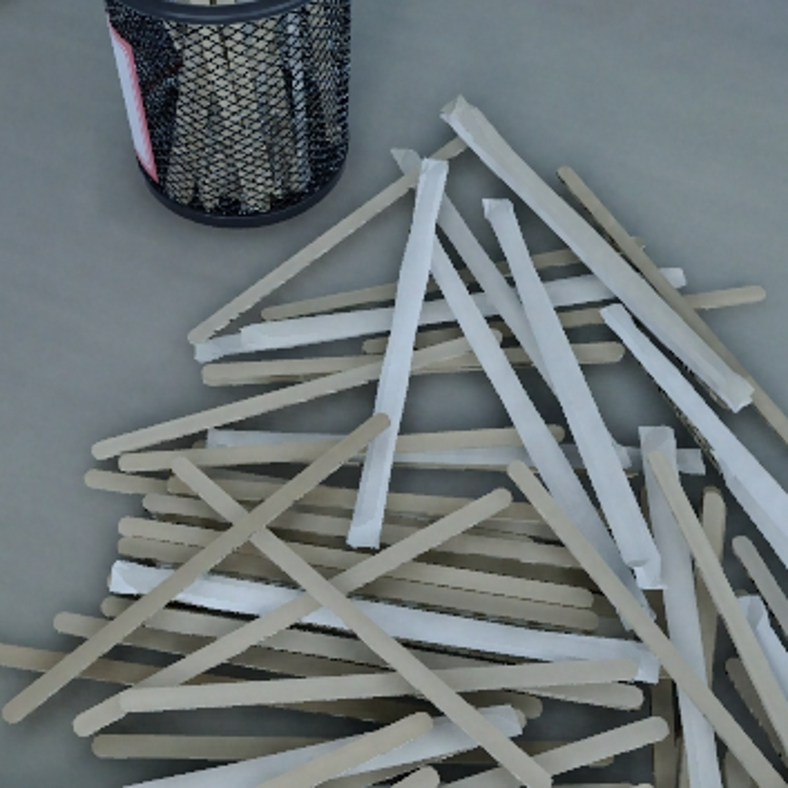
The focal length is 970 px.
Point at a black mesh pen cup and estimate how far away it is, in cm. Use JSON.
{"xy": [143, 10], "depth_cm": 28.2}
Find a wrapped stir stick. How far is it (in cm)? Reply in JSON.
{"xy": [469, 139], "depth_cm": 36.5}
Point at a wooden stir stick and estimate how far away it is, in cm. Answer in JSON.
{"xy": [206, 324], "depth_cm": 33.4}
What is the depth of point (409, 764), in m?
0.254
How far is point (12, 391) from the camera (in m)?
0.329
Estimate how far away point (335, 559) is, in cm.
28.5
